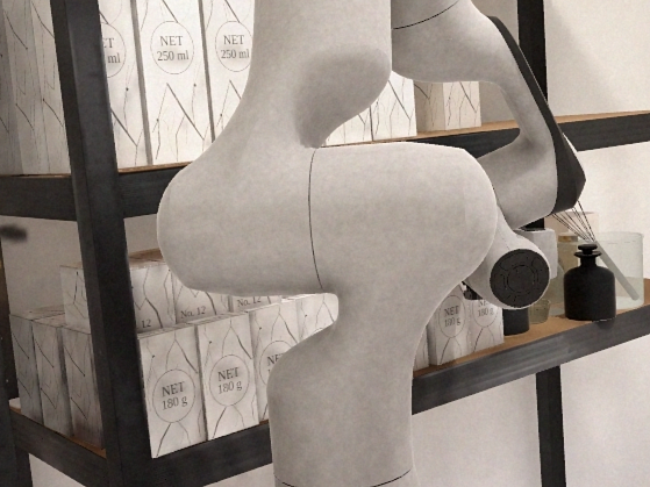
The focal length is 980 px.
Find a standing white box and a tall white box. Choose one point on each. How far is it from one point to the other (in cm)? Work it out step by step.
Standing white box: at (235, 401), depth ≈ 120.0 cm
Tall white box: at (155, 34), depth ≈ 115.2 cm
Gap across the image ≈ 44.9 cm
Depth gap = 120.0 - 115.2 = 4.8 cm
Straight-line distance = √(gap across the image² + depth gap²) = √(44.9² + 4.8²) = 45.2 cm
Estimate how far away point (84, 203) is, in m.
1.08
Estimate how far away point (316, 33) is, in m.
0.73
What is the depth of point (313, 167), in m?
0.70
